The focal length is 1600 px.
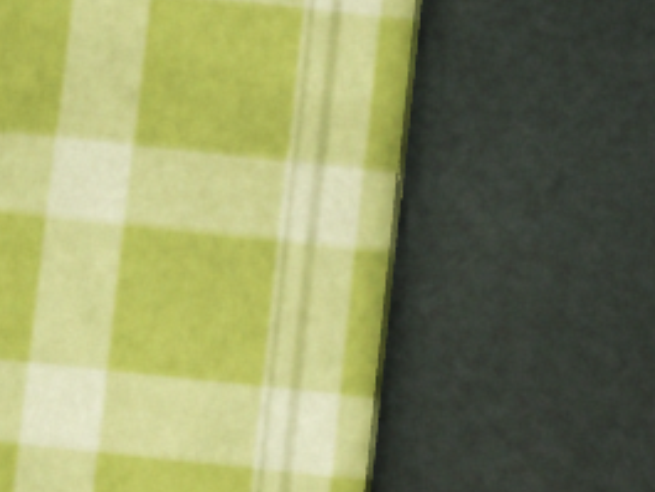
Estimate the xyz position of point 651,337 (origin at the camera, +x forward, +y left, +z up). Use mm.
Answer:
(282, -57, -16)

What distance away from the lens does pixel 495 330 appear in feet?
0.93

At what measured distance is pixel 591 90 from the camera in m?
0.29

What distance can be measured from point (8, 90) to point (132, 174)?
2.6 cm

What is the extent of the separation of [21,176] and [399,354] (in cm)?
7.3

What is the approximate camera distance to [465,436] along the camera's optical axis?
0.28 meters

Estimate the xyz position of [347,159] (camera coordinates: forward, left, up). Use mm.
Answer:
(281, -3, 15)

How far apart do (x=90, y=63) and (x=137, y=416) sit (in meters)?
0.06

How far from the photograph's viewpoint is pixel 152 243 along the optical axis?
0.915 feet

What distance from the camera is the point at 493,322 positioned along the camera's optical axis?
282mm

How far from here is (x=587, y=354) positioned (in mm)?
282

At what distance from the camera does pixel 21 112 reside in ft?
0.92

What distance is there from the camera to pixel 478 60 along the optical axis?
28.9cm

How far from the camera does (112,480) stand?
27.3cm

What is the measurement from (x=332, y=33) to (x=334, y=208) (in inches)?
1.22

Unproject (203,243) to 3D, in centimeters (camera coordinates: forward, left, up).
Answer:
(27.9, 2.1, 0.0)

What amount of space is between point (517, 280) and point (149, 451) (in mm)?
71
